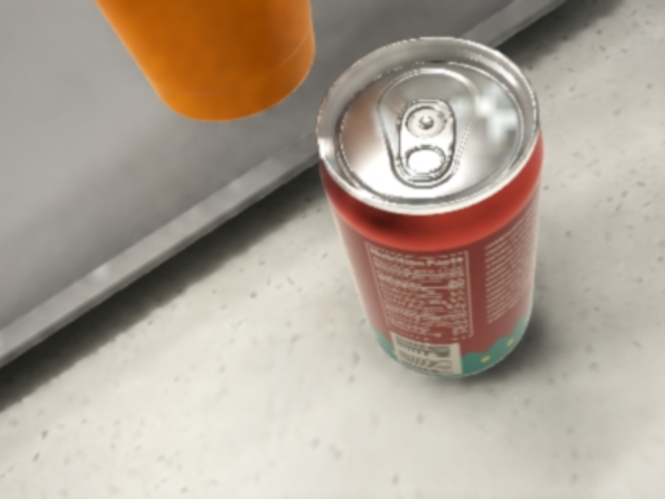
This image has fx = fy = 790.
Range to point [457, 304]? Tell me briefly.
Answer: Around 213 millimeters.
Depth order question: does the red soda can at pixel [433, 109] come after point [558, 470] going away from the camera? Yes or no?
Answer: no
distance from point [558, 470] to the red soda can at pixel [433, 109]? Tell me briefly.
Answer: approx 123 millimeters
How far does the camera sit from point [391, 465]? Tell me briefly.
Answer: Depth: 254 millimeters.
